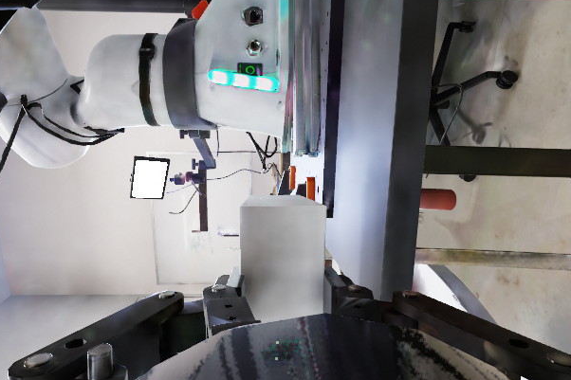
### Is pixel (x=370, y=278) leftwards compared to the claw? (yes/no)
No.

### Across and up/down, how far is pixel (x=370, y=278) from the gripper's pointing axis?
Right: 0.059 m / down: 0.011 m.

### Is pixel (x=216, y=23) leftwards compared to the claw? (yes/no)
Yes.

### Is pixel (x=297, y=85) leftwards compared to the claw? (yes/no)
No.

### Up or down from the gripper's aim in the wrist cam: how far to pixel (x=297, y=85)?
Up: 0.147 m.

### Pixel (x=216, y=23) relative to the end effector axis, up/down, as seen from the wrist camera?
Up: 0.225 m.

